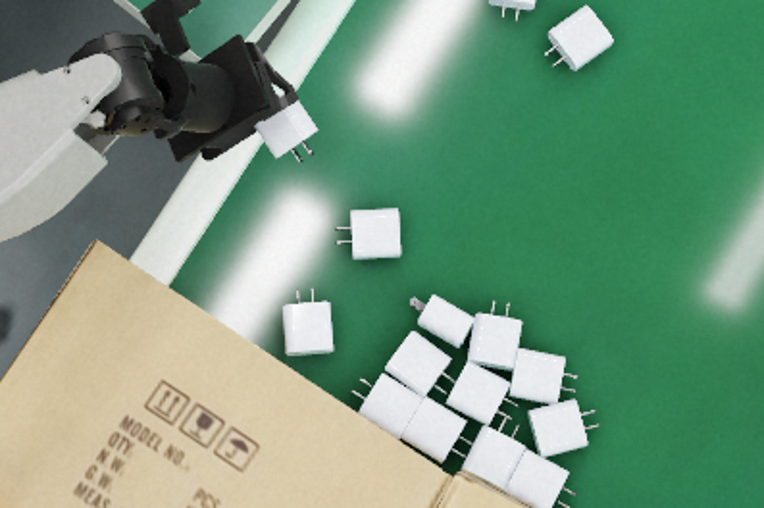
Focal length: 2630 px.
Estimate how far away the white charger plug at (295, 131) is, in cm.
231.4
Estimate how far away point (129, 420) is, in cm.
225.6
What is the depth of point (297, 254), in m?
2.35
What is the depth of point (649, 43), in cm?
239.6
